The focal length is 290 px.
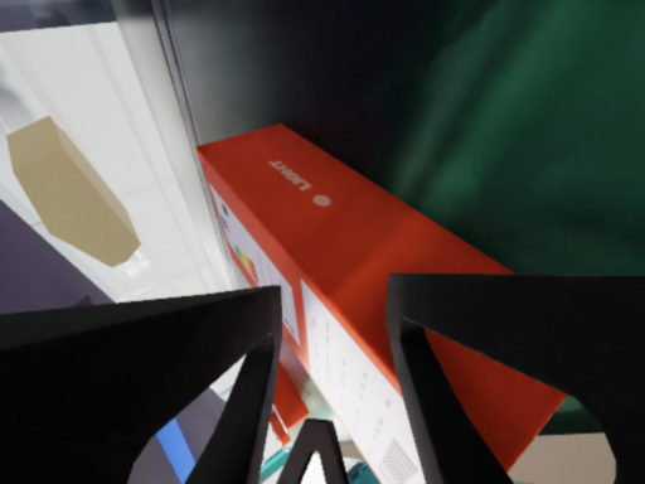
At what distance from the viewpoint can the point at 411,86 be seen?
0.102m

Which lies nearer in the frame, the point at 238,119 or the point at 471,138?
the point at 471,138

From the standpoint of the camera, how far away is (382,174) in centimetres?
13.2

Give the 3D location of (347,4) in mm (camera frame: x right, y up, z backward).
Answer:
(9, 89, -110)

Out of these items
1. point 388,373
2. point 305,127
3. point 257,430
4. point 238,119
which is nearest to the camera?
point 257,430

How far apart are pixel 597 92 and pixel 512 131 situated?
1.9 cm

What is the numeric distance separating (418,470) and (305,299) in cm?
6.2

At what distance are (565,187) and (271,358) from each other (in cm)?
8.5

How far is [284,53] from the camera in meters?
0.158

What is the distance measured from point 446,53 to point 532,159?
40mm

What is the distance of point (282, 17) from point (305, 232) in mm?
113

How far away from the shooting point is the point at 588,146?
6.9cm

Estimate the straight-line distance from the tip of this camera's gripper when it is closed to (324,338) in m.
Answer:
0.035

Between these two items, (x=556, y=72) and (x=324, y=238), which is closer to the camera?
(x=556, y=72)

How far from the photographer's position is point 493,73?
0.079m

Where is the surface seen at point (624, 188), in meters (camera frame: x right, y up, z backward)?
(0.068, 0.012, -0.067)

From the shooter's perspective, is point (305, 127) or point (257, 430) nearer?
point (257, 430)

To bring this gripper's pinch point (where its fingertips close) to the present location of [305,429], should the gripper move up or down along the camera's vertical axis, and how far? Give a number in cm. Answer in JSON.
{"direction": "down", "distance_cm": 9.3}

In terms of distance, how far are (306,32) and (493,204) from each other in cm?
11.2

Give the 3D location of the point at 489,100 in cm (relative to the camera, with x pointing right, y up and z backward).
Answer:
(4.7, 4.0, -8.3)

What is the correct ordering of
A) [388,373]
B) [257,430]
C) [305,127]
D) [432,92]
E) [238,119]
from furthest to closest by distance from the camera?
1. [238,119]
2. [305,127]
3. [432,92]
4. [388,373]
5. [257,430]

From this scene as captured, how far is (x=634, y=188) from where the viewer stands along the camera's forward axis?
0.215 feet

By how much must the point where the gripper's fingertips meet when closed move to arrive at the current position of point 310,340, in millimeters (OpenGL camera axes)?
(-9, -27, -48)

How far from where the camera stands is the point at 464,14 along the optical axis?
0.079m

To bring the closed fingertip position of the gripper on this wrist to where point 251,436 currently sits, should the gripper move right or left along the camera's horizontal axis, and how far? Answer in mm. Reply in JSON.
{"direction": "left", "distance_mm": 16}

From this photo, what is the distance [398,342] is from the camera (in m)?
0.068

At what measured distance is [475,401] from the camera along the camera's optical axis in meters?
0.069
